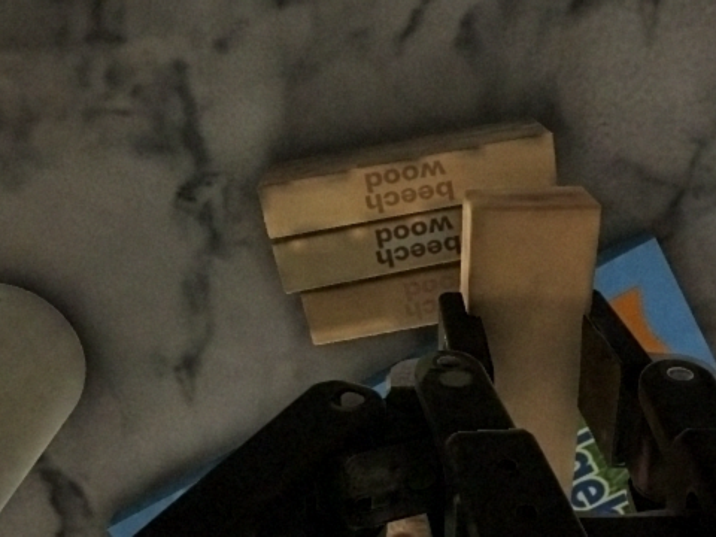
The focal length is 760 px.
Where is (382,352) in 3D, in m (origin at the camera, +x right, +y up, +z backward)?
(0.008, -0.026, -0.235)

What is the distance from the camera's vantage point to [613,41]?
0.667 feet

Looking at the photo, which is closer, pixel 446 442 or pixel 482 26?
pixel 446 442

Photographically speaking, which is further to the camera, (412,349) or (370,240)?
(412,349)

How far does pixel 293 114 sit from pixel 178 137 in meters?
0.033

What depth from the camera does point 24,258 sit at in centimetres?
22.5

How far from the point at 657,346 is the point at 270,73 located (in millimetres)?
137

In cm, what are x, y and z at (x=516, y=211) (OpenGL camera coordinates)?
(3.0, 1.1, -14.5)

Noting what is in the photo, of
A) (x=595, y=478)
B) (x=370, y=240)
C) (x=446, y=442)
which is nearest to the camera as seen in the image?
(x=446, y=442)

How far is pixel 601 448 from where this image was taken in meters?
0.144

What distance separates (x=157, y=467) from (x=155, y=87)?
12.2cm

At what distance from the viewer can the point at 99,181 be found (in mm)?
217

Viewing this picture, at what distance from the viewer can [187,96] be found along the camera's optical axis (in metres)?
0.209

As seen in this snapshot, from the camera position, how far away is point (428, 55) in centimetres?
20.5

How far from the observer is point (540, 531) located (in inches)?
3.26

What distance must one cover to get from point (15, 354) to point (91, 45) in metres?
0.085

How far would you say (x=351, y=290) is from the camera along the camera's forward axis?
0.200 meters

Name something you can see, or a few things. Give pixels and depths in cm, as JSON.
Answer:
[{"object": "wooden block", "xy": [397, 190], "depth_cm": 19.1}]
